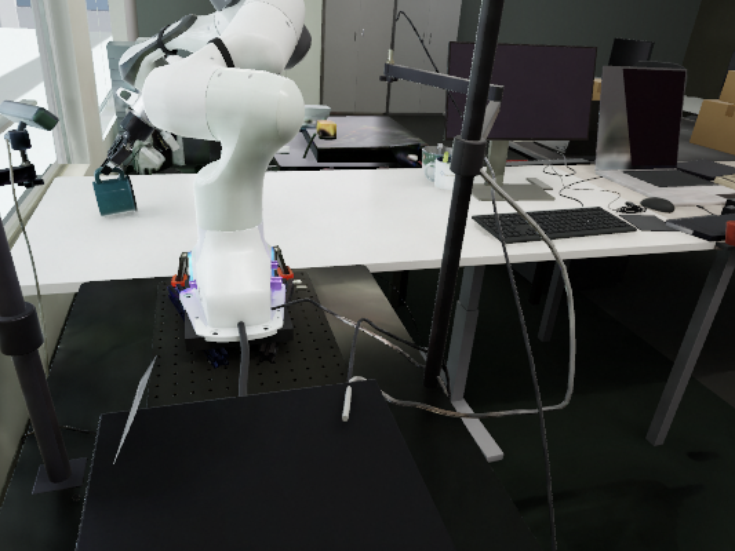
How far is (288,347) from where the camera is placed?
92.7 cm

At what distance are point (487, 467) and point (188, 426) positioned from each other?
0.392 meters

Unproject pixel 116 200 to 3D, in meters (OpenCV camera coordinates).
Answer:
(-0.662, -0.198, 1.432)

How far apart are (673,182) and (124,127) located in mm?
1926

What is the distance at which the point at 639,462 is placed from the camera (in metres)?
1.960

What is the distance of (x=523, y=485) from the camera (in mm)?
1824

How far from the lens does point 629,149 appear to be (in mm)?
2228

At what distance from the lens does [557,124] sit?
1.782 metres

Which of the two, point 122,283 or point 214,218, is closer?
point 214,218

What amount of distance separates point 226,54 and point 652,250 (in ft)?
4.171

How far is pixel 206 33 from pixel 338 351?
2.442ft

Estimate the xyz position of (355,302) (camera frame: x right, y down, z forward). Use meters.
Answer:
(-0.026, 0.054, 1.106)

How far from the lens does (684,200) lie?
6.256 ft

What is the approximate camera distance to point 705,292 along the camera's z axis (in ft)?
5.846

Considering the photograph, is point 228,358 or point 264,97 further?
point 228,358

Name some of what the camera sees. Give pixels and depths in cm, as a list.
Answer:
- keyboard (582,227): 158.5 cm
- laptop (635,143): 223.0 cm
- dark teal mug (115,189): 142.9 cm

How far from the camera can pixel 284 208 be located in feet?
5.312

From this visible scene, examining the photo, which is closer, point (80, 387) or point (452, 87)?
point (80, 387)
